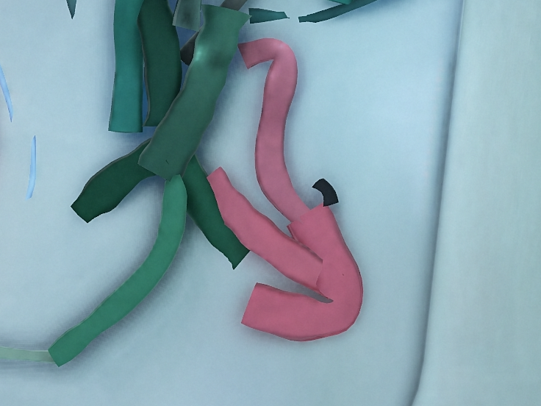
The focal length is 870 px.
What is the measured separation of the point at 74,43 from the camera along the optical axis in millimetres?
275

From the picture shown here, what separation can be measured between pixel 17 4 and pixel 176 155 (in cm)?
7.5

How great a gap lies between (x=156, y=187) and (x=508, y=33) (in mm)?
113

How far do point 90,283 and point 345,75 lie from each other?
101 mm

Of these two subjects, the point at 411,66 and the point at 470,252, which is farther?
the point at 411,66

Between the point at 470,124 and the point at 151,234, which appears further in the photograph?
the point at 151,234

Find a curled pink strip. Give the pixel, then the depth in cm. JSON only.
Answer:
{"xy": [331, 278], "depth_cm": 25.5}

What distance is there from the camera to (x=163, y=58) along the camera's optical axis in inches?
10.46

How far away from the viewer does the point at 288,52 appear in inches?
10.63

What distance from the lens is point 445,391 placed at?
0.219 metres

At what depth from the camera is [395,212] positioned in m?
0.263

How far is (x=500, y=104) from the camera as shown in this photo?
0.696ft

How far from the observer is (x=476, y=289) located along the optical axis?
20.8 centimetres

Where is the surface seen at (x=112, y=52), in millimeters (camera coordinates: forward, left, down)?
(275, 50, -48)

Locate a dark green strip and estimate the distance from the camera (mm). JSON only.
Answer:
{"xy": [154, 40], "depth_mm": 267}

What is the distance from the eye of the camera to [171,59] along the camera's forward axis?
265mm

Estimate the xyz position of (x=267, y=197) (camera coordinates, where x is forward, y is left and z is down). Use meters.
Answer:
(0.263, 0.001, -0.002)

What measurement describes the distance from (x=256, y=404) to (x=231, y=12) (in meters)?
0.117
